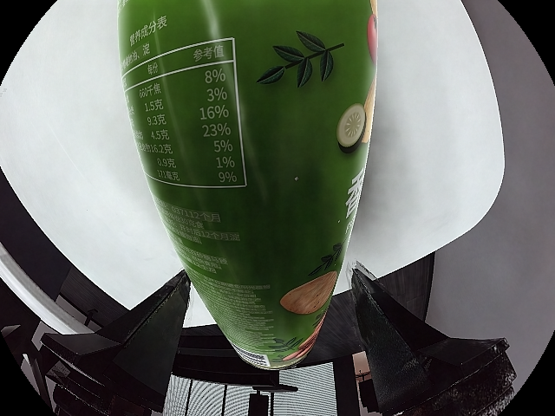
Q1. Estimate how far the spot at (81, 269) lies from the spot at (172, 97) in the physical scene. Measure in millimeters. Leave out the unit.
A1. 307

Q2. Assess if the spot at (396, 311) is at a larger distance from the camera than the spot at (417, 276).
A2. No.

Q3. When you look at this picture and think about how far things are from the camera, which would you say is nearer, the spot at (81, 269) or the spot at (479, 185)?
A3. spot at (479, 185)

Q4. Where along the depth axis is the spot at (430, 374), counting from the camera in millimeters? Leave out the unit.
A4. 36

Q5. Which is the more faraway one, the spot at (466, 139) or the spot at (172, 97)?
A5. spot at (466, 139)

